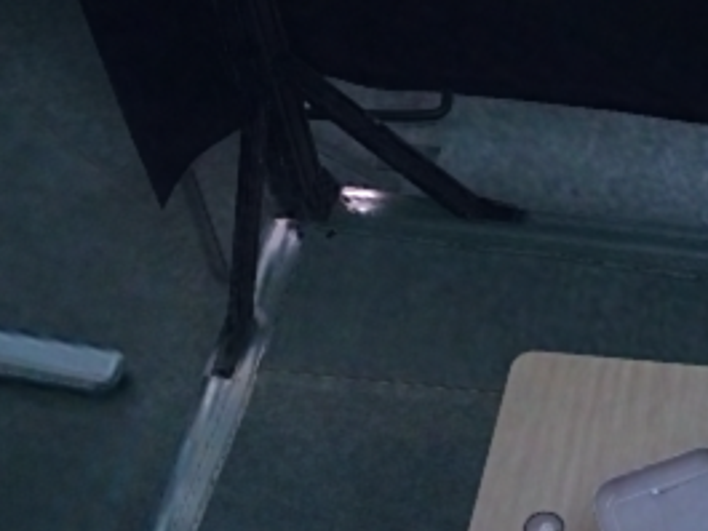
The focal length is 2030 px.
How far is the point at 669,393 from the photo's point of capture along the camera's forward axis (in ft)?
7.788

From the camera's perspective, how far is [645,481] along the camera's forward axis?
2188mm

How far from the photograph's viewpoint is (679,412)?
235.3cm

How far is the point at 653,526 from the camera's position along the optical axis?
2156 mm

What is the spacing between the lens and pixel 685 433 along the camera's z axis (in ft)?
7.652

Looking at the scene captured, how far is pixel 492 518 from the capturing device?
7.558ft

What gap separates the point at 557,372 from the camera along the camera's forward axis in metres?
2.424

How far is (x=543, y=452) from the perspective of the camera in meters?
2.351

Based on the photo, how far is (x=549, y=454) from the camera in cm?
234.8
